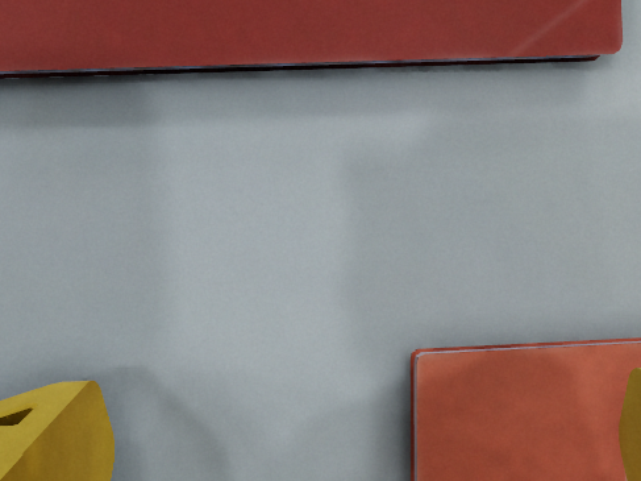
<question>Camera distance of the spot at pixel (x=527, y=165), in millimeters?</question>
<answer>Approx. 115 millimeters.</answer>
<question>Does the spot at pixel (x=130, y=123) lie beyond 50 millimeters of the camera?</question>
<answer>Yes.</answer>
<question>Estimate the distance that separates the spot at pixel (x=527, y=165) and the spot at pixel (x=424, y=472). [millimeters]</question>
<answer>Approx. 52 millimeters.</answer>
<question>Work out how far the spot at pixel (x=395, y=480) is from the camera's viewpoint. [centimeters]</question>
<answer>Approx. 11.6 centimeters.</answer>
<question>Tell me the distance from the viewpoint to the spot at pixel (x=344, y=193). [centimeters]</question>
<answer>Approx. 11.1 centimeters.</answer>
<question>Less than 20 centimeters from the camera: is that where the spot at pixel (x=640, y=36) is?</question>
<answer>Yes.</answer>
